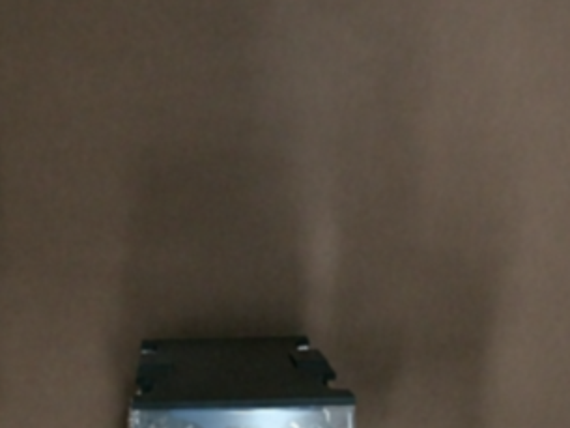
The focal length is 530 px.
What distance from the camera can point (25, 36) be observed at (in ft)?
0.29

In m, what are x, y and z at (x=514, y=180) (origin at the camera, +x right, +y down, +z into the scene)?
(0.040, -0.006, 0.112)

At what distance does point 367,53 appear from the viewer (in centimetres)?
10.2

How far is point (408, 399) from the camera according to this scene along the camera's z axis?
115mm

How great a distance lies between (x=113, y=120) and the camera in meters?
0.09

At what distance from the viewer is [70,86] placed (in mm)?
91

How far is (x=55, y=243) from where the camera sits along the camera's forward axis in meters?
0.09

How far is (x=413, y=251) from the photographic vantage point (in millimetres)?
110

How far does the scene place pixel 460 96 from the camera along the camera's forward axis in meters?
0.11

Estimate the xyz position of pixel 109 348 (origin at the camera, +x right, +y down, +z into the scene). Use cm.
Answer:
(-3.5, 2.6, 10.0)

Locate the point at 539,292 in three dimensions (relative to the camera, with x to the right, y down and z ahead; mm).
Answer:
(46, 15, 117)

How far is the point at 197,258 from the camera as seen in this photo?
0.331 ft
